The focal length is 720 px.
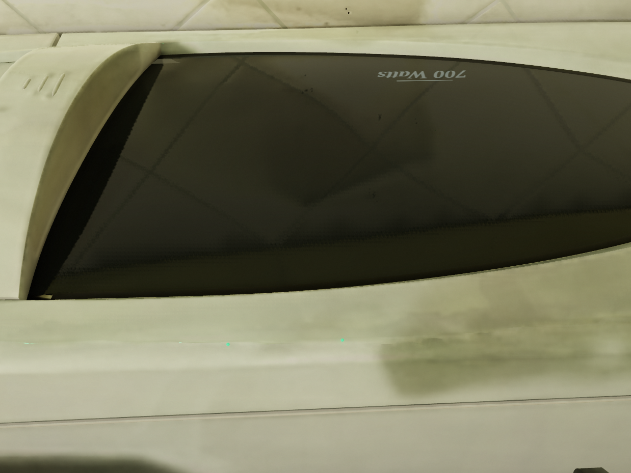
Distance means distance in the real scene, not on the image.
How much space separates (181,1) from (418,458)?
0.29m

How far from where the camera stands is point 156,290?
24.0 centimetres

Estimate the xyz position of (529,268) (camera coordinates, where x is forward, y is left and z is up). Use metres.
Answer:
(0.242, -0.072, -0.011)

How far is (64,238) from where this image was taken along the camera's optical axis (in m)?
0.26

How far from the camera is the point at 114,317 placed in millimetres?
223

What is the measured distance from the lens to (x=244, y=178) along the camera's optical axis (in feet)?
0.95

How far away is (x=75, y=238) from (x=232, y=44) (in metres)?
0.17

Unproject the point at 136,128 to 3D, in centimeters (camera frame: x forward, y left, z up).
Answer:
(32.1, 8.0, 4.8)

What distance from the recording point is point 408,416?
23.6cm

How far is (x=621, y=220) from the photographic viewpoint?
0.27m

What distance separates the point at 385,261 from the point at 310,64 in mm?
156

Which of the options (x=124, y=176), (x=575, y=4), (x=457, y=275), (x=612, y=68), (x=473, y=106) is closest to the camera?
(x=457, y=275)

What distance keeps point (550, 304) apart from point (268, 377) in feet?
0.30

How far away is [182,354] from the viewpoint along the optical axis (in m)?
0.21

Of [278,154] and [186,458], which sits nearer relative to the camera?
[186,458]

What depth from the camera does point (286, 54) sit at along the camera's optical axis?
38.2 centimetres

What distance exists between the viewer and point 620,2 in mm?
434

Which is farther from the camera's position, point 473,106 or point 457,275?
point 473,106

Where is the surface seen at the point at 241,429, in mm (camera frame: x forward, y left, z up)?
(235, 24, -63)

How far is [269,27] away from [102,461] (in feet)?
0.91

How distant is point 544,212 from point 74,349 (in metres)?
0.17

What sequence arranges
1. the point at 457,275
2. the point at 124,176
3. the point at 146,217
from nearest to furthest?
1. the point at 457,275
2. the point at 146,217
3. the point at 124,176

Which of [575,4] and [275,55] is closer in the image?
[275,55]
